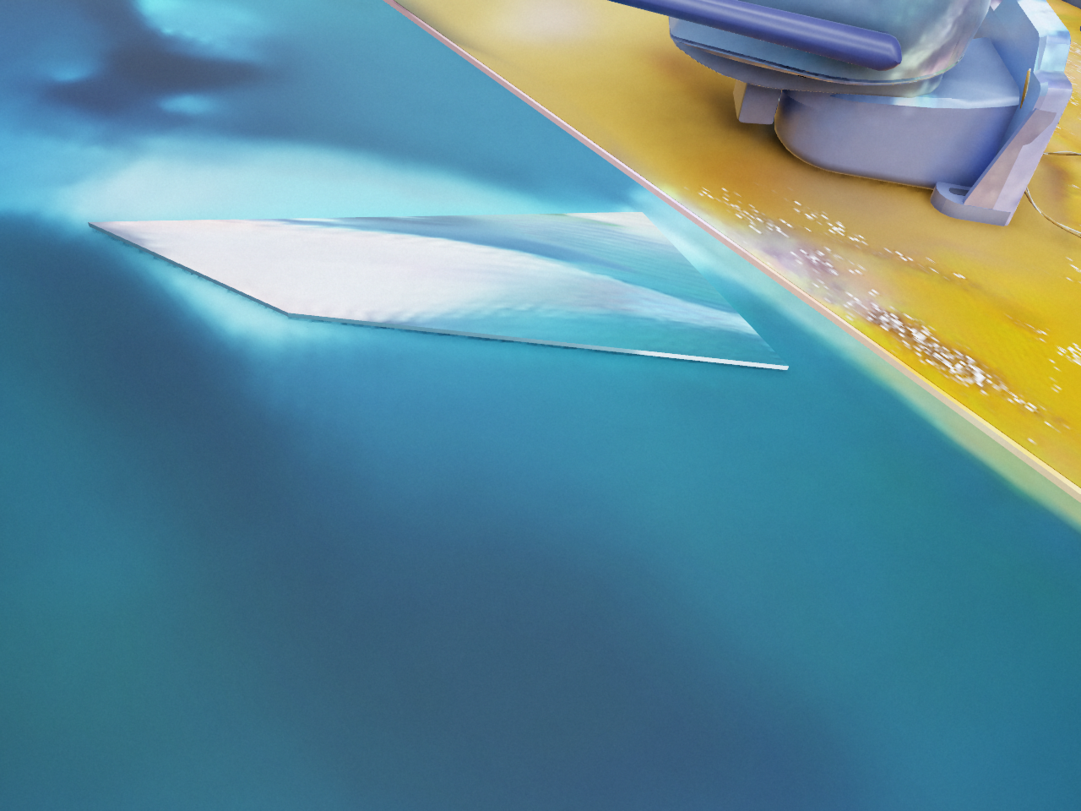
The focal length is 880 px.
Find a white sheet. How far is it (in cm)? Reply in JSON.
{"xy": [641, 304], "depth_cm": 32.8}
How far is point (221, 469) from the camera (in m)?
0.26
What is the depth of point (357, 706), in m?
0.22
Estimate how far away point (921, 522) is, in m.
0.29
